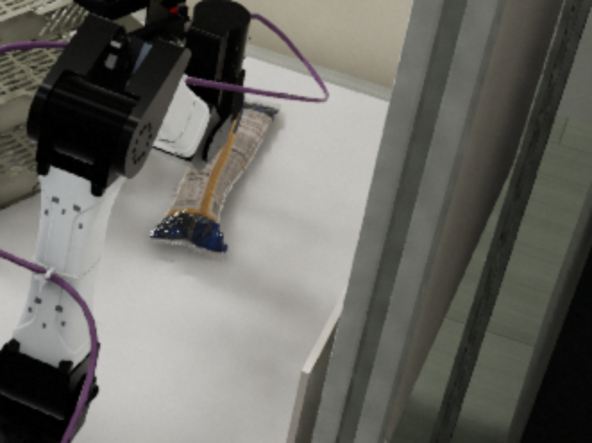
I need to know which is nearer the camera, the spot at (152, 27) or the spot at (101, 97). Answer in a sentence.
The spot at (101, 97) sits closer.
How far into the scene is the spot at (498, 58), counting from the camera? Tell me briefly.
Approximately 1.40 m.
For this image, determine the depth of the spot at (279, 90). Answer in a sentence.
It's 2.06 m away.
Which one is less deep in the scene, the spot at (492, 263) or the spot at (249, 233)? Answer in a sentence.
The nearer one is the spot at (249, 233).
Depth of the spot at (308, 75) from the viewer? Answer in a sentence.
Its depth is about 2.11 m.
I need the actual distance from the spot at (279, 90) to the spot at (308, 75), not the on-screen one. Tell me briefly.
Around 0.07 m, point to point.
